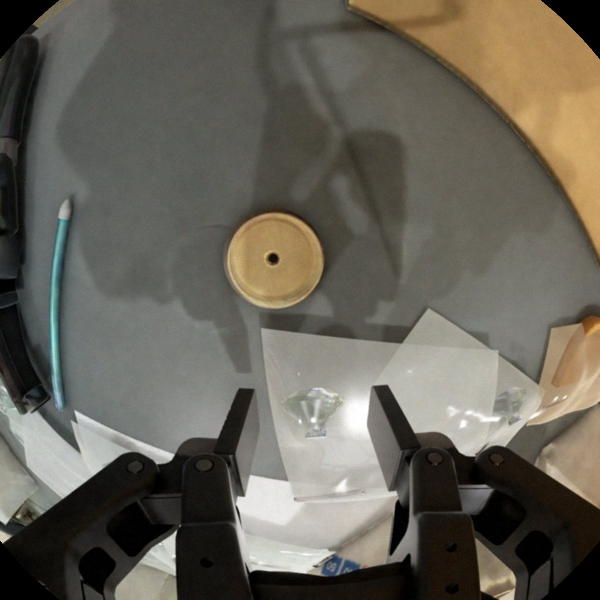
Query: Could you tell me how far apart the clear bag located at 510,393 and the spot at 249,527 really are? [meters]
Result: about 0.200 meters
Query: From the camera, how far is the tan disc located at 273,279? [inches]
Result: about 4.2 inches
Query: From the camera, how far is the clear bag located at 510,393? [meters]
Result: about 0.108 meters
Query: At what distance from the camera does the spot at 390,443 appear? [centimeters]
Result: about 7.2 centimeters
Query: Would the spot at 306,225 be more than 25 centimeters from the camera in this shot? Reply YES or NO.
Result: NO
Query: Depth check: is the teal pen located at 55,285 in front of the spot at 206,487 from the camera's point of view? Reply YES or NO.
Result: NO
